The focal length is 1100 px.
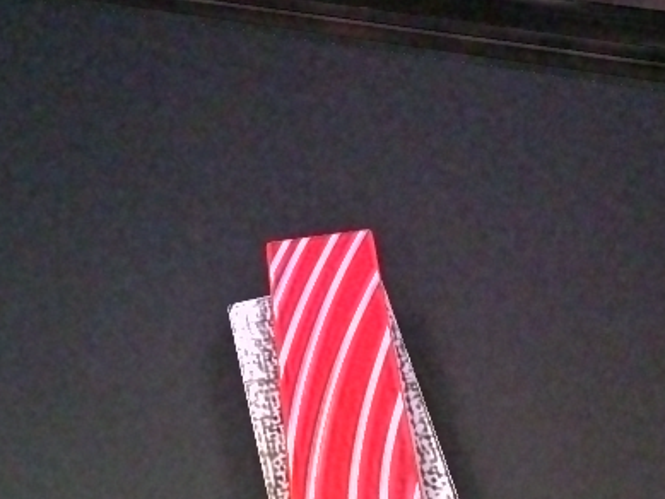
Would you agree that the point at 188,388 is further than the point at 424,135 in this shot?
No

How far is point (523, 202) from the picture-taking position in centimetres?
29.3

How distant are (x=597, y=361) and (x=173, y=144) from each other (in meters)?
0.14

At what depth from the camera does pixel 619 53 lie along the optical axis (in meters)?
0.32

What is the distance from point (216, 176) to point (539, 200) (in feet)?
0.29

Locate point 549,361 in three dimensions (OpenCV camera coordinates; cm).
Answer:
(5.2, 2.7, 26.1)

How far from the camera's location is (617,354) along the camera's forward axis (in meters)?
0.26

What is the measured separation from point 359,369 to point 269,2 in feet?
0.53

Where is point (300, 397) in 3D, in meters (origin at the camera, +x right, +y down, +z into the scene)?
(-0.007, 0.030, 0.222)

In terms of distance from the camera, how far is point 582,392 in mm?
255

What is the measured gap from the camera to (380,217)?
294mm

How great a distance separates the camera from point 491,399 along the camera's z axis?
0.26 metres

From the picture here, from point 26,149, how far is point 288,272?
0.385ft

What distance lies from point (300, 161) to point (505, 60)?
2.83 inches

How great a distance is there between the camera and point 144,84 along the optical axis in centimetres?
33.7

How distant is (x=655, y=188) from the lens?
292 millimetres

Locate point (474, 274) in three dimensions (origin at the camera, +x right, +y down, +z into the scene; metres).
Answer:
(0.036, 0.006, 0.280)

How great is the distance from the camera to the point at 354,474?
21.0 cm

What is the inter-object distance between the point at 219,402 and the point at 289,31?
137 millimetres

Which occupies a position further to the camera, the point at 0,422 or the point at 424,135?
the point at 424,135
